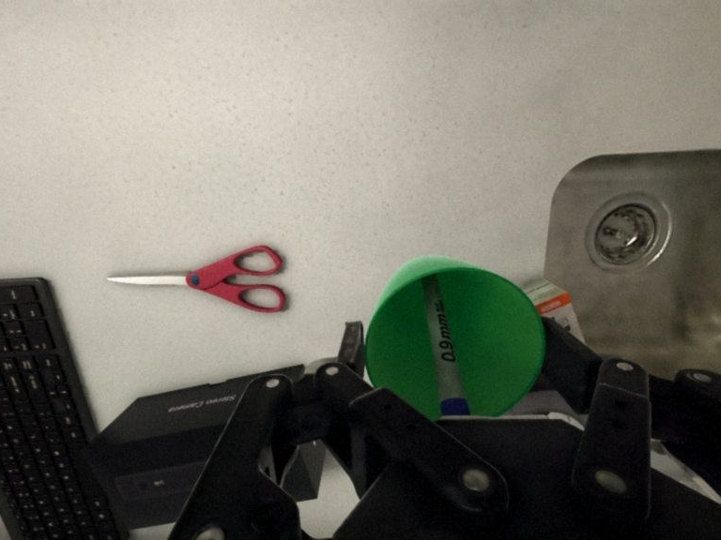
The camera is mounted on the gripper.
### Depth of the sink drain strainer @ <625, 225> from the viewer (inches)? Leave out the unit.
18.8

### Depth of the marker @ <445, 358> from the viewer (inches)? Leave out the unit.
6.2

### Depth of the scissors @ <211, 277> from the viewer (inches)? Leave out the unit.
13.0

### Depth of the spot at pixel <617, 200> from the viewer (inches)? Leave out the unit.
17.4

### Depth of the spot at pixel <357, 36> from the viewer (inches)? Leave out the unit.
10.7

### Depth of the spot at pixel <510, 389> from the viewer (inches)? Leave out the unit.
6.0

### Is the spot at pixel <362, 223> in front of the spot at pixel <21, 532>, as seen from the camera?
yes

